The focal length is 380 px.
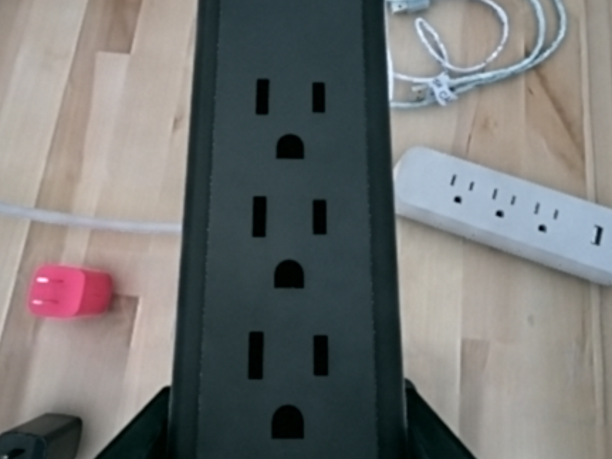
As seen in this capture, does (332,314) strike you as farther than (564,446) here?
No

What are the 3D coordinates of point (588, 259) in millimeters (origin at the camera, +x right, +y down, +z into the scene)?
(183, 19, 252)

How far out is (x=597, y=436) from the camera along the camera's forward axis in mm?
264

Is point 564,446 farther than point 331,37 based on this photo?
Yes

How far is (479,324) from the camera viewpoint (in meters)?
0.274

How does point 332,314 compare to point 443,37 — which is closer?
point 332,314

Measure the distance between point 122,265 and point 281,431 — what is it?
0.241 meters

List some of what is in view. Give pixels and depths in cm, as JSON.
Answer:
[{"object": "black usb charger plug", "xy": [14, 449], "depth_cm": 21.4}, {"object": "white power strip", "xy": [570, 243], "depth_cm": 25.3}, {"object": "pink usb charger plug", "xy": [61, 301], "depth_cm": 23.1}]

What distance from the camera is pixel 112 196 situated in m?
0.282

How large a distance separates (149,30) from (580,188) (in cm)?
36.6

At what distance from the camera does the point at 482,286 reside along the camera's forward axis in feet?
0.914

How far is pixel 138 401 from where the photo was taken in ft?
0.847

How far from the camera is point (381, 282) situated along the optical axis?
0.263 feet

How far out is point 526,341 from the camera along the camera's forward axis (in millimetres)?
273

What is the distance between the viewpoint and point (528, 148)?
298 millimetres

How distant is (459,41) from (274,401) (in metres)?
0.333

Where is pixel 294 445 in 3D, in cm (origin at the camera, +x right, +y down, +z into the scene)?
(-0.2, 4.0, 7.2)

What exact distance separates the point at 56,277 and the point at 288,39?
225 millimetres
